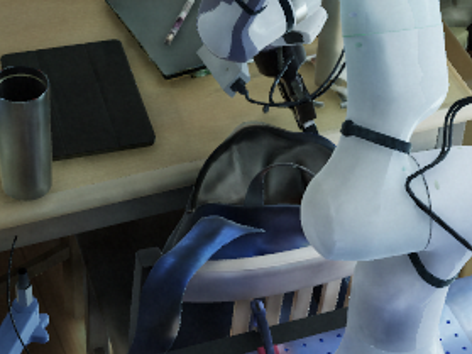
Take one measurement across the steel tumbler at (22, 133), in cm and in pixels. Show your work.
Real size ≈ 19.8 cm
Endpoints: (18, 66), (26, 201)
Apparent size = √((26 - 18)² + (201 - 66)²) = 135 px
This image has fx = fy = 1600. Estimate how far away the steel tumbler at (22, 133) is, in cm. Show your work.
Depth = focal length · real size / apparent size = 1600 · 19.8 / 135 = 234.7 cm
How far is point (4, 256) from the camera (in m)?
3.283
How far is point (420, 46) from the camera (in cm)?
172.2
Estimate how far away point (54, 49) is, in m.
2.535
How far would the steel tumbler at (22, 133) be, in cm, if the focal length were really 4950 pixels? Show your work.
Depth = focal length · real size / apparent size = 4950 · 19.8 / 135 = 726.0 cm
